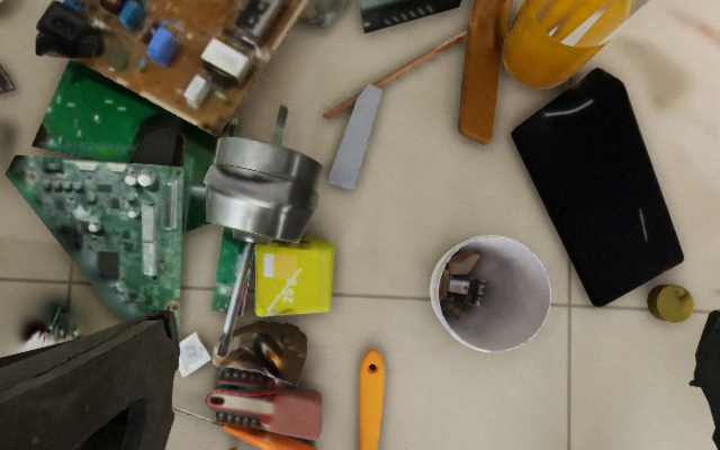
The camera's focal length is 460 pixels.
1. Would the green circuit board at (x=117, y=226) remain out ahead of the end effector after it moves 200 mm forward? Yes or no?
yes
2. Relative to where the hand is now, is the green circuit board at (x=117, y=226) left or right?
Hmm, left.
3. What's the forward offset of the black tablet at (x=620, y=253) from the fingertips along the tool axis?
25 cm more.
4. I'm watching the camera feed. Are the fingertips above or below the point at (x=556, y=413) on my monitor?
The fingertips appear above the point at (x=556, y=413) in the picture.
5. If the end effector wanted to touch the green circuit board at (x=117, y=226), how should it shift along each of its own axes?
It's 19 cm left, 9 cm down and 24 cm forward.
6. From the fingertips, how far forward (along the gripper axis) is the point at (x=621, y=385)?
Around 21 cm forward.
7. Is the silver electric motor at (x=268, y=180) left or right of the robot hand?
Left, I think.
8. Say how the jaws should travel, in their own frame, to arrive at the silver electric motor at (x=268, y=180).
Using the gripper's own axes, the move from the fingertips to the silver electric motor at (x=268, y=180) is 7 cm left, 5 cm down and 22 cm forward.
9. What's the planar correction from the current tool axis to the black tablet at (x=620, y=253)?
Aligning the claw with the black tablet at (x=620, y=253) in the end effector's frame takes 19 cm right and 12 cm down.
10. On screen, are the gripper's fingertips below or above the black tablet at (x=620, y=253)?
In the picture, the gripper's fingertips are below the black tablet at (x=620, y=253).
